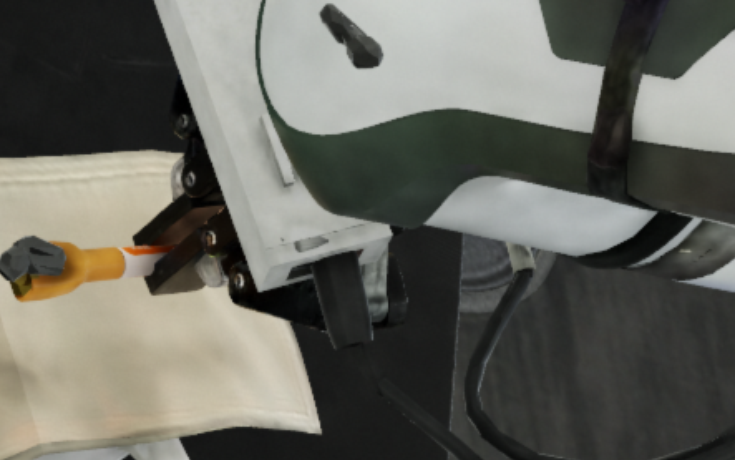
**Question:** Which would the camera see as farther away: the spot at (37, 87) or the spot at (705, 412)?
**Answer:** The spot at (705, 412).

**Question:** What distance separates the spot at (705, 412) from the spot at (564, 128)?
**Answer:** Around 2.19 m.

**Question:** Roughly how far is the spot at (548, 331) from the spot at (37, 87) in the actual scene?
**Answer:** Around 1.55 m.

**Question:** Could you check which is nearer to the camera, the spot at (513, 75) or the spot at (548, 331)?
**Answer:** The spot at (513, 75).

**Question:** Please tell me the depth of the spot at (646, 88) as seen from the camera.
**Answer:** Around 1.08 m.

